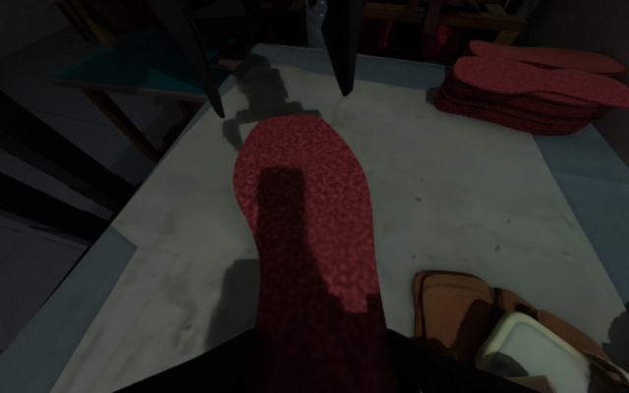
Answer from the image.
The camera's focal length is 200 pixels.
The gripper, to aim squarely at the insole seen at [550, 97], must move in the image up.
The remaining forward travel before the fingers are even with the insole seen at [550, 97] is 7.8 inches.
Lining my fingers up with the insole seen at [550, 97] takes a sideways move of 13.4 inches to the right.
